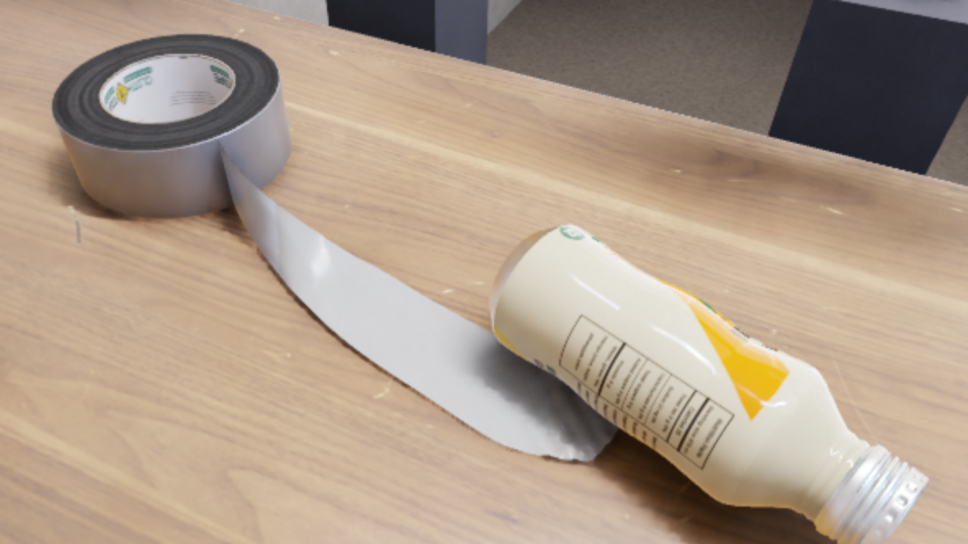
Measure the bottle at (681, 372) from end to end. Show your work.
Real span ≈ 15.6 cm
Endpoints: (513, 250), (840, 488)
Apparent span = √((840 - 513)² + (488 - 250)²) = 404 px
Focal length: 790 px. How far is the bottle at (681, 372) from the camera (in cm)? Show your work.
Distance from the camera = focal length · real span / apparent span = 790 · 15.6 / 404 = 30.5 cm
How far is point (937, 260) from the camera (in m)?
0.433
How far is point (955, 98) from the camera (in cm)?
66.3
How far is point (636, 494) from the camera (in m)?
0.335
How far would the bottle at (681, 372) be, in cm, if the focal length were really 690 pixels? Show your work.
Distance from the camera = focal length · real span / apparent span = 690 · 15.6 / 404 = 26.6 cm
